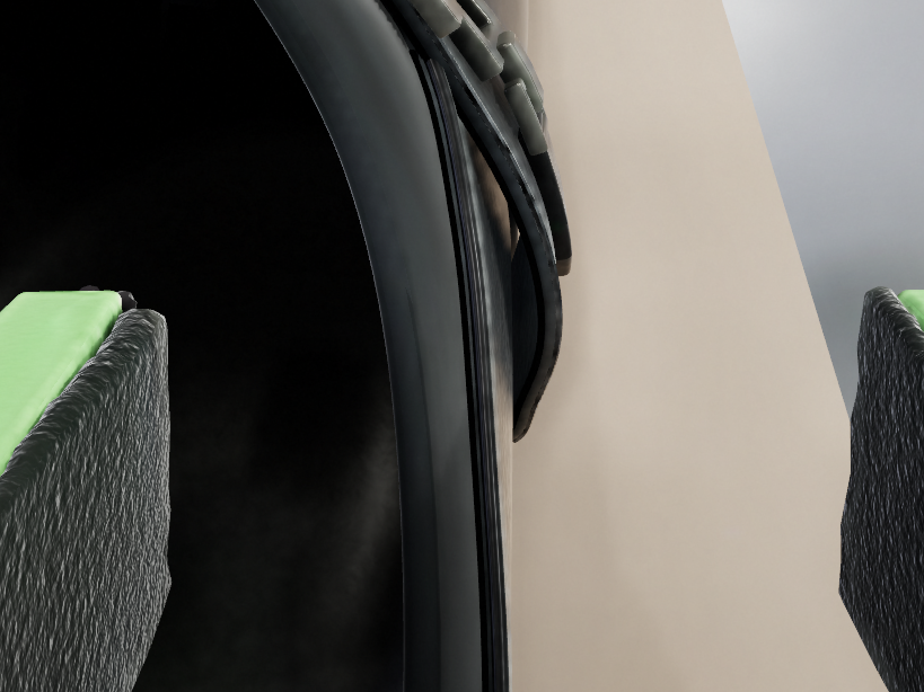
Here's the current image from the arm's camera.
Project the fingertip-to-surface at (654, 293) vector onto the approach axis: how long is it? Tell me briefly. Approximately 0.091 m.
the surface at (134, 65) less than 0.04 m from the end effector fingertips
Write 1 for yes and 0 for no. 0
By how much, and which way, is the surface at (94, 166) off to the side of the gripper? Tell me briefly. Should be 0.047 m left.
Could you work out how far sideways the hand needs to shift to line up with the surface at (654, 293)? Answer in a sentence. I'd say 0.026 m right.
